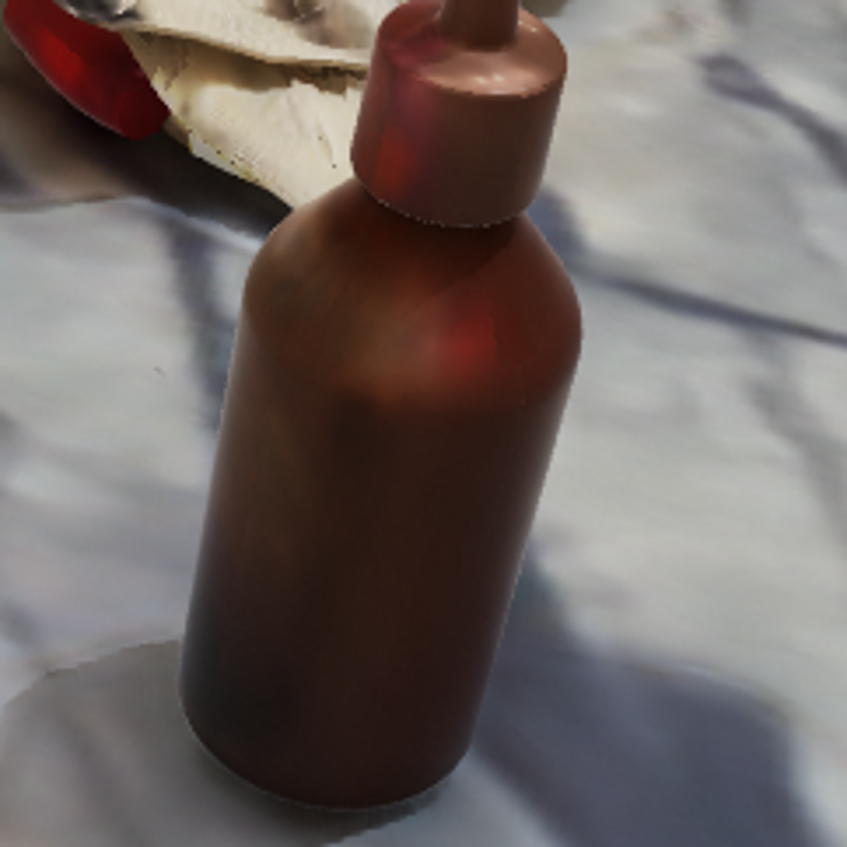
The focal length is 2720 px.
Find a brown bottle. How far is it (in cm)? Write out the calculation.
Position in the image: (372, 614)
Edges: (214, 465), (528, 536)
Size in pixels = sqrt((528 - 214)**2 + (536 - 465)**2) = 322 px
True size ~ 4.4 cm
Distance from the camera = focal length * true size / size in pixels = 2720 * 4.4 / 322 = 37.2 cm
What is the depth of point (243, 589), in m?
0.381
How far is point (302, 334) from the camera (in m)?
0.352
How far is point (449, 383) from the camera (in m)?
0.347
